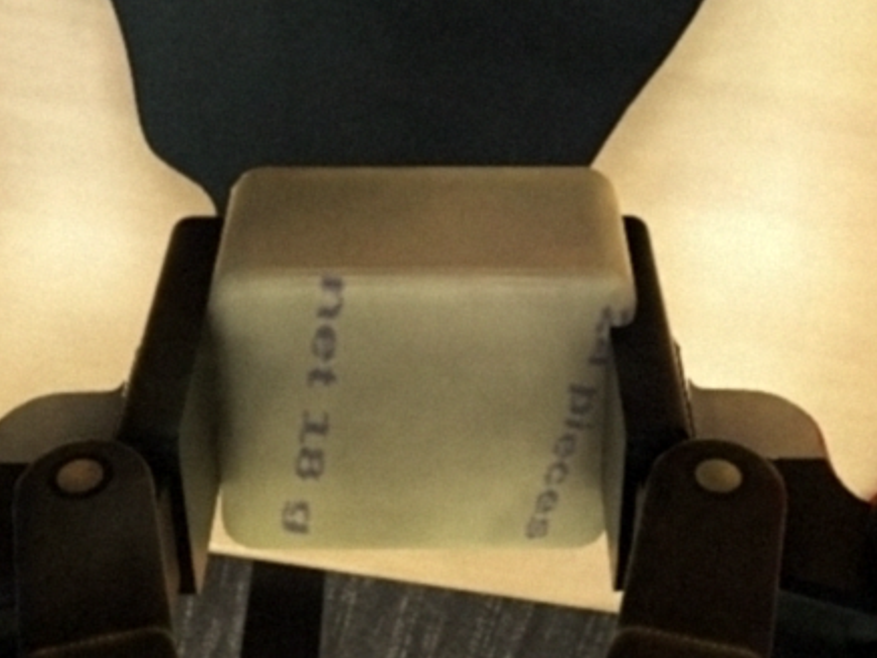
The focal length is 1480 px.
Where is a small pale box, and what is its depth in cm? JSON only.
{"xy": [425, 383], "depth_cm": 15.3}
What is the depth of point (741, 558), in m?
0.121
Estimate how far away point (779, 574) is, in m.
0.125
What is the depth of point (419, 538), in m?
0.165
